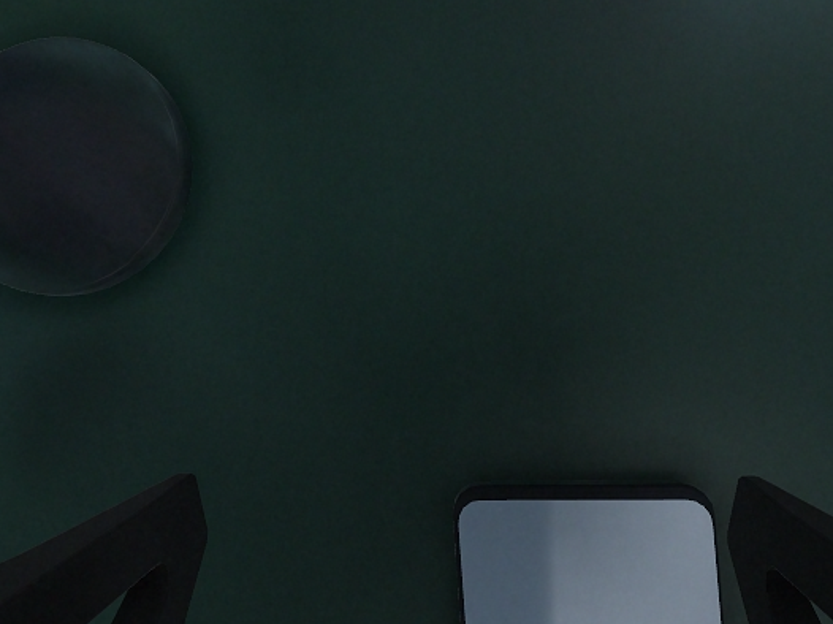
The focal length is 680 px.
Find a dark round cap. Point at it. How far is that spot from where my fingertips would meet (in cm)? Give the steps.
Where the fingertips would meet: pixel (464, 504), depth ≈ 11.5 cm
Dark round cap: pixel (67, 165), depth ≈ 18.1 cm
Forward = object depth - fingertip depth = 18.1 - 11.5 = 6.6 cm
Right of the fingertips ≈ -10.5 cm
Down from the fingertips ≈ -7.2 cm
Total distance = √(forward² + right² + down²) = √(6.6² + (-10.5)² + (-7.2)²) = 14.3 cm
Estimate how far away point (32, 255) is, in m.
0.18
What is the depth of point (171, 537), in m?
0.10
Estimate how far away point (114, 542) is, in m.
0.09
